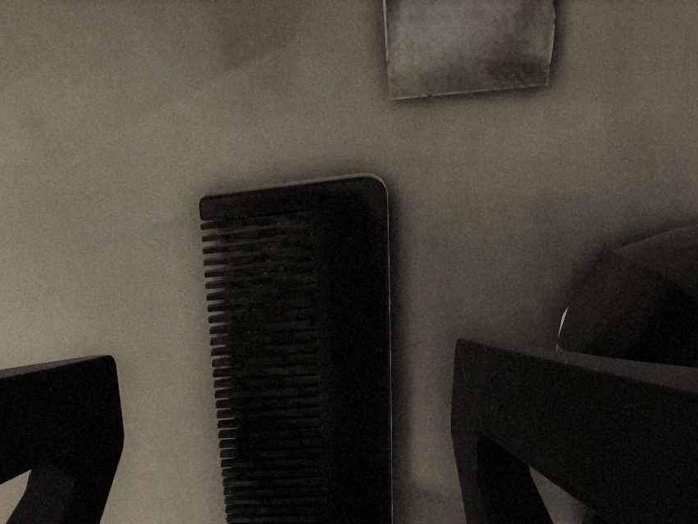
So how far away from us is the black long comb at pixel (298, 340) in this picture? 10.0 centimetres
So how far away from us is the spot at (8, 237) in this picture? 9.9 centimetres
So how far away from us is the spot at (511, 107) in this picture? 9.3 centimetres
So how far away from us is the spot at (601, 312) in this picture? 8.6 centimetres
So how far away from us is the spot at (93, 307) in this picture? 10.2 centimetres
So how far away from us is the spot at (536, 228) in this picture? 9.9 centimetres
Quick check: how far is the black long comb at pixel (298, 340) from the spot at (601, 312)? 4.6 centimetres
